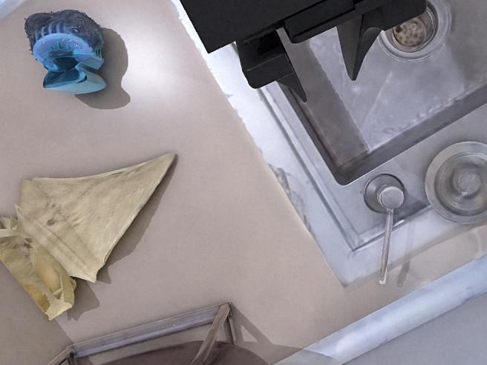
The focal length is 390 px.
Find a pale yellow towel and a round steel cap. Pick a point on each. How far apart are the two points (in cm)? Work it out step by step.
Pale yellow towel: at (83, 215), depth ≈ 47.2 cm
Round steel cap: at (456, 176), depth ≈ 41.6 cm
Gap in the image plane ≈ 42.4 cm
Depth gap = 47.2 - 41.6 = 5.6 cm
Straight-line distance = sqrt(gap in the image plane^2 + depth gap^2) = sqrt(42.4^2 + 5.6^2) = 42.8 cm
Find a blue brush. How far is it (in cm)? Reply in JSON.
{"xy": [80, 59], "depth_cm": 41.8}
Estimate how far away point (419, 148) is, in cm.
43.3
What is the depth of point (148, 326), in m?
0.48
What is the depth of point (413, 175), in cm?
43.7
